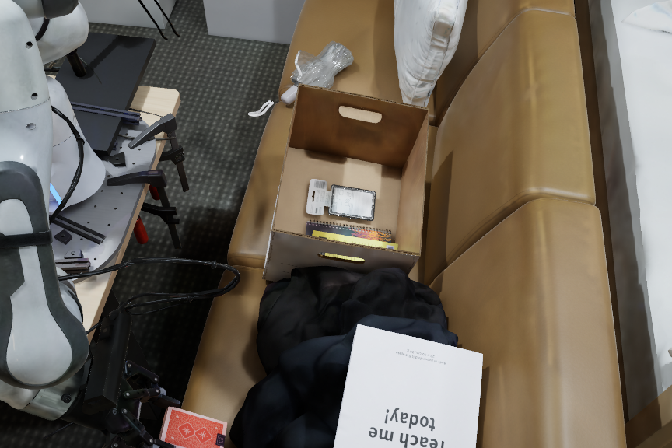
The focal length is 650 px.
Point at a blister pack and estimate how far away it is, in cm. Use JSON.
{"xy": [358, 201], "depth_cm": 166.4}
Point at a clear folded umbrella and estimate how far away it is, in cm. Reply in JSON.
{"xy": [331, 64], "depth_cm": 191.5}
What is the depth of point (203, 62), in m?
2.684
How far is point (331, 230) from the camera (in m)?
1.625
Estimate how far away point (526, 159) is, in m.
1.312
